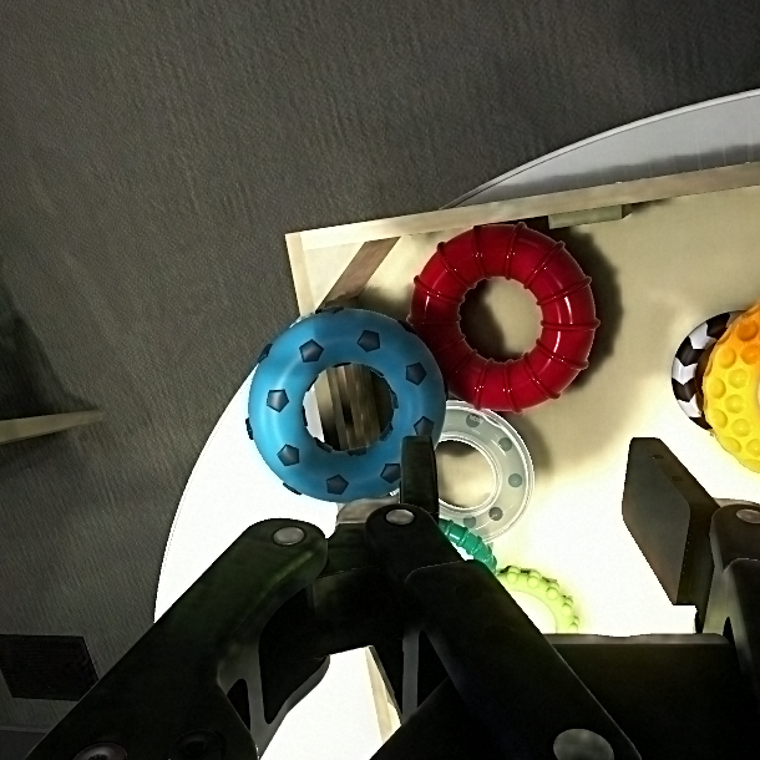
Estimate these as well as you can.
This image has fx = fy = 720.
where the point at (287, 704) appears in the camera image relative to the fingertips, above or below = below
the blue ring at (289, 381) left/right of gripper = left
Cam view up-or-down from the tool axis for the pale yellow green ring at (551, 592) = down
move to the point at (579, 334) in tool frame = 54 millimeters right, 11 millimeters down, 170 millimeters forward
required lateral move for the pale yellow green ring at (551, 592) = right
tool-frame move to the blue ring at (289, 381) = 80 millimeters left, 30 millimeters down, 160 millimeters forward
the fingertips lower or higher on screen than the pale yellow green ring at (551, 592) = higher
